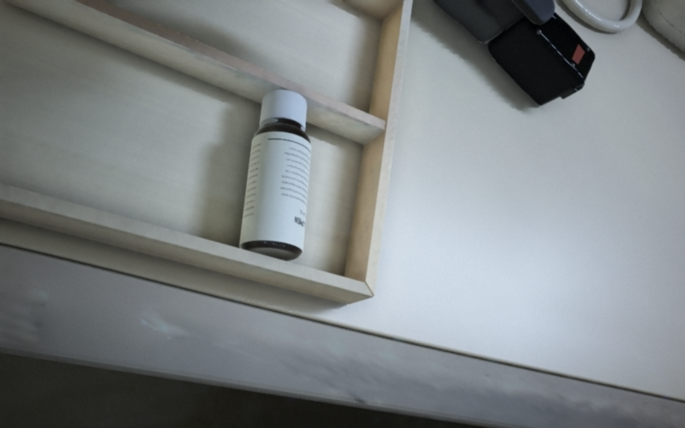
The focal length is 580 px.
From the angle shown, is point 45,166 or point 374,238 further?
point 374,238

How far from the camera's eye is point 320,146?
297 mm

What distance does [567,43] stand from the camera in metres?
0.364

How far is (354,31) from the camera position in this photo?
0.329 metres

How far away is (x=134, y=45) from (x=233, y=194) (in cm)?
7.9

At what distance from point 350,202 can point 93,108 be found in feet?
0.418

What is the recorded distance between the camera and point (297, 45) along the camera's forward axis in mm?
307

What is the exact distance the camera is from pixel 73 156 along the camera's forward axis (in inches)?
9.35

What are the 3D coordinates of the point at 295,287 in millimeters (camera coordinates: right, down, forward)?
(-22, 34, 263)

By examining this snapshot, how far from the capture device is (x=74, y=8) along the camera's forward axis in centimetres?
23.9

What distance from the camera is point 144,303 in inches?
9.39

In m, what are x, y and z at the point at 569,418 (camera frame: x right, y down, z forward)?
(0.130, 0.118, 0.330)

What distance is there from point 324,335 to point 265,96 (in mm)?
116

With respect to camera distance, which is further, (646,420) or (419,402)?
(646,420)

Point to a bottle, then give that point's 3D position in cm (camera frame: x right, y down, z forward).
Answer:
(273, 196), at (-2.9, -0.7, 24.4)

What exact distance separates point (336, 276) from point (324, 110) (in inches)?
3.31

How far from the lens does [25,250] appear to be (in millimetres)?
224

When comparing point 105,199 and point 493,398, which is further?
point 493,398
